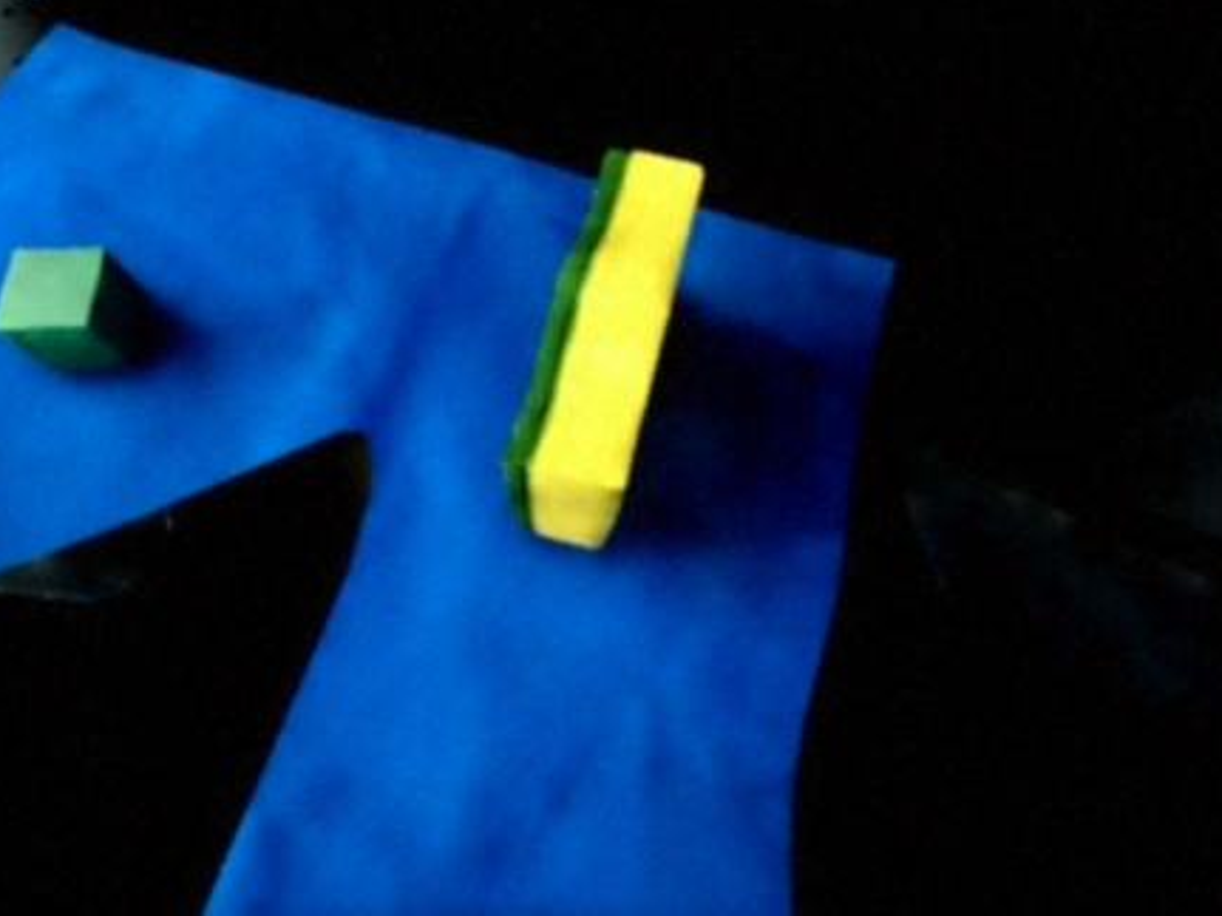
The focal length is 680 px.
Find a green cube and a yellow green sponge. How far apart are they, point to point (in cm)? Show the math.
Green cube: pixel (63, 285), depth ≈ 21.9 cm
Yellow green sponge: pixel (585, 489), depth ≈ 15.9 cm
Difference across the image ≈ 17.6 cm
Depth difference = 21.9 - 15.9 = 6.0 cm
Straight-line distance = sqrt(difference across the image^2 + depth difference^2) = sqrt(17.6^2 + 6.0^2) = 18.6 cm
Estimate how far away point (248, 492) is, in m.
0.080
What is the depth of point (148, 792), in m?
0.061
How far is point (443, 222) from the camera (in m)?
0.273
